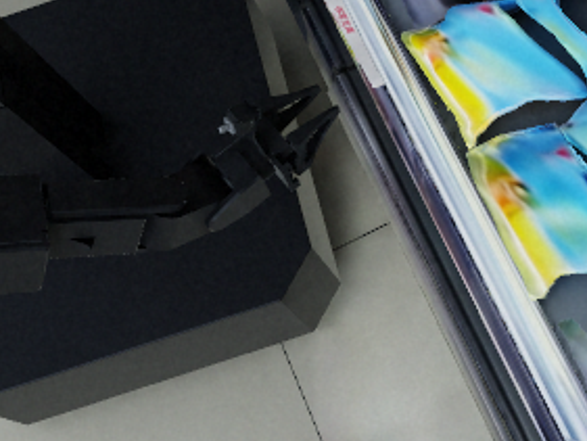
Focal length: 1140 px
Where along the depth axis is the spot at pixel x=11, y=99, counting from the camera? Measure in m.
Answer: 1.43 metres
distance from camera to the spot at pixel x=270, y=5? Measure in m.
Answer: 2.04 metres
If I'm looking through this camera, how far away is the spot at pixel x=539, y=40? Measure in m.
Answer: 1.01 metres
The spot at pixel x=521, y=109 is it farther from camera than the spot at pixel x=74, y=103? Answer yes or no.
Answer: No
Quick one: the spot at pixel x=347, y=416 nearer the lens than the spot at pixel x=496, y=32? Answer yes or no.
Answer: No
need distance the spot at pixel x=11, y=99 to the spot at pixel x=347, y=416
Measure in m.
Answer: 0.72 metres
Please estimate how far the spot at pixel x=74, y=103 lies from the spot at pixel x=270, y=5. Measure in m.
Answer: 0.52 metres
